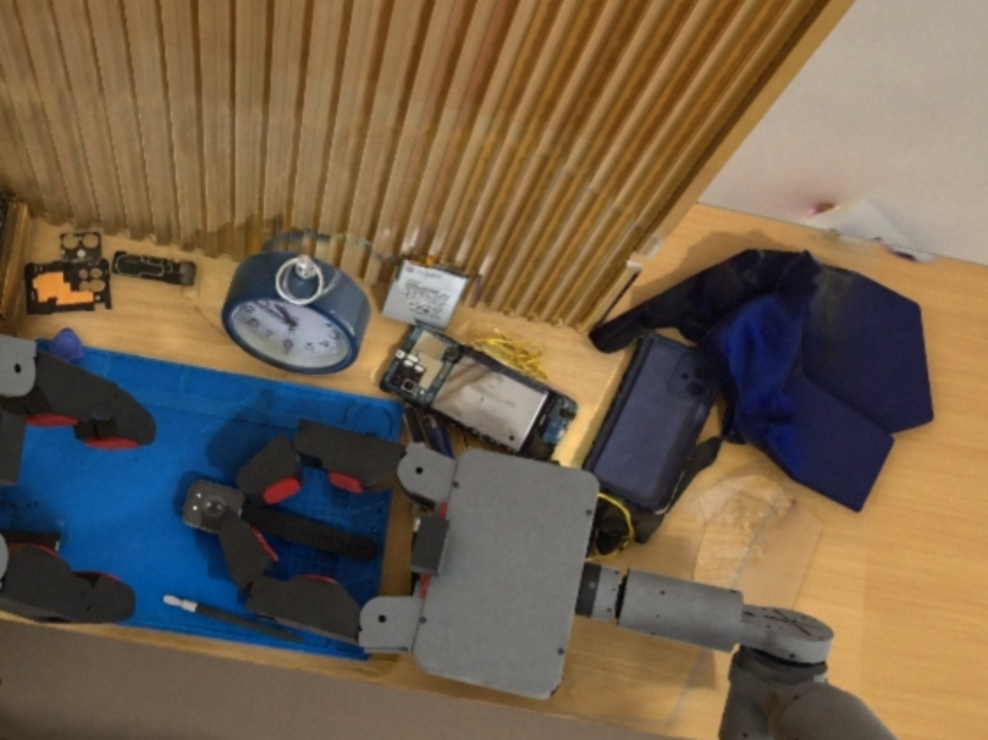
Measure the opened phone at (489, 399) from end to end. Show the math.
True size ~ 16.4 cm
Opposite edges: (397, 353), (564, 436)
Size in pixels = sqrt((564 - 397)**2 + (436 - 353)**2) = 186 px
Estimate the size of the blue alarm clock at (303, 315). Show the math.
True size ~ 11.4 cm
Opposite edges: (228, 290), (364, 335)
Size in pixels = sqrt((364 - 228)**2 + (335 - 290)**2) = 143 px
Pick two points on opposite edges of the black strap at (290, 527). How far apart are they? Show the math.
True size ~ 11.9 cm
Opposite edges: (239, 512), (376, 553)
Size in pixels = sqrt((376 - 239)**2 + (553 - 512)**2) = 143 px
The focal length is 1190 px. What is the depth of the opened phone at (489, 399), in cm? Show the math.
Depth = focal length * true size / size in pixels = 1190 * 16.4 / 186 = 104.9 cm
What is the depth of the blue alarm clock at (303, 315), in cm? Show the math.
Depth = focal length * true size / size in pixels = 1190 * 11.4 / 143 = 94.9 cm
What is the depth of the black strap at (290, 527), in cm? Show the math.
Depth = focal length * true size / size in pixels = 1190 * 11.9 / 143 = 99.0 cm
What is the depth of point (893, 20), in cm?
86.4
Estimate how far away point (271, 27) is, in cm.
74.5
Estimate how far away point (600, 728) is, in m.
1.751
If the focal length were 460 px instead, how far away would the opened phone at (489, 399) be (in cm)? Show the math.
Depth = focal length * true size / size in pixels = 460 * 16.4 / 186 = 40.6 cm
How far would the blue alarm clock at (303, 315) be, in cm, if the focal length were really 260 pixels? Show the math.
Depth = focal length * true size / size in pixels = 260 * 11.4 / 143 = 20.7 cm
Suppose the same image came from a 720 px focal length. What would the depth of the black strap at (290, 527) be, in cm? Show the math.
Depth = focal length * true size / size in pixels = 720 * 11.9 / 143 = 59.9 cm
